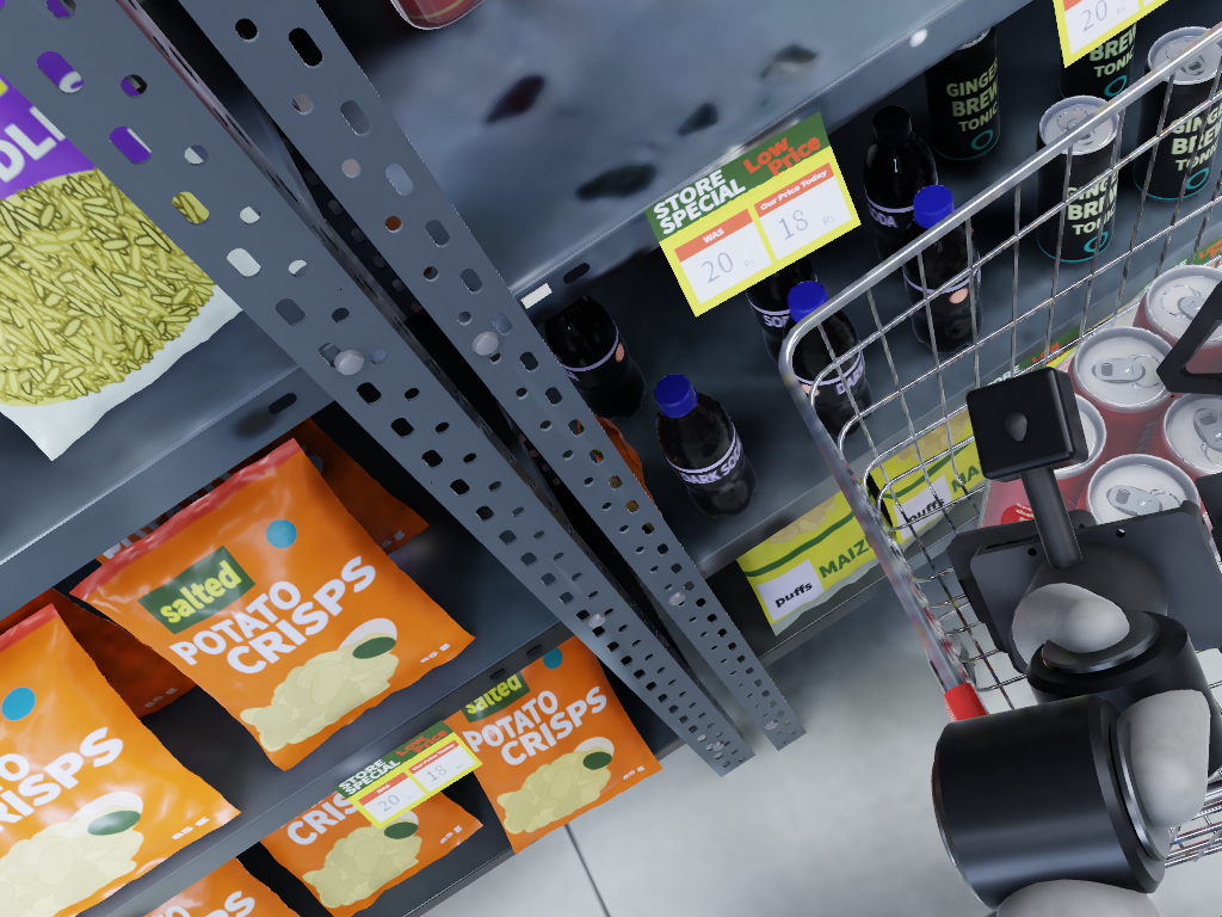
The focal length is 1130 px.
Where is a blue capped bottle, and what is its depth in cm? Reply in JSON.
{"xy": [715, 485], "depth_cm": 85.3}
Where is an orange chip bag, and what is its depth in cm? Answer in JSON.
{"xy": [223, 605], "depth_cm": 79.0}
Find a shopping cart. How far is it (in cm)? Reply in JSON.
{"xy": [966, 700], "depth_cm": 51.4}
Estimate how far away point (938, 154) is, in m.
1.016
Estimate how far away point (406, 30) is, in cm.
71.9
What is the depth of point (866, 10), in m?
0.600
